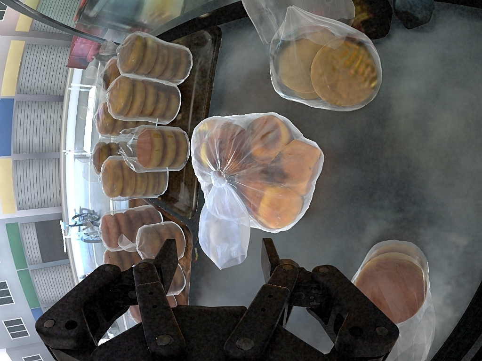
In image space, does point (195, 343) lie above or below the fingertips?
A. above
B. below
B. below
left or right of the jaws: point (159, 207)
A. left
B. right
A. left
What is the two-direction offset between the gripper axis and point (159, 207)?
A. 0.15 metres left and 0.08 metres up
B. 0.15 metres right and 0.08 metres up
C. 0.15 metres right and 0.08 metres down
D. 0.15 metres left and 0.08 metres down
D. 0.15 metres left and 0.08 metres down
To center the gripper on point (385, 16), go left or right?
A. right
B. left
A. right
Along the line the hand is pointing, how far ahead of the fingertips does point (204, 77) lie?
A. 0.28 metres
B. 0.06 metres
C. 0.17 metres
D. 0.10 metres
A. 0.28 metres
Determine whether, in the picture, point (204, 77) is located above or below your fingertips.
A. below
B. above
B. above
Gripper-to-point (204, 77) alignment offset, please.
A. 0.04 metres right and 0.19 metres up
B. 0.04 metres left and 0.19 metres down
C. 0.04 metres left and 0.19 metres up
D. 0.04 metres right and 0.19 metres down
C. 0.04 metres left and 0.19 metres up
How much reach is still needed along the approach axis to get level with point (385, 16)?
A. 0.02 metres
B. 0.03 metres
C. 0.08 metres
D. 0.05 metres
D. 0.05 metres
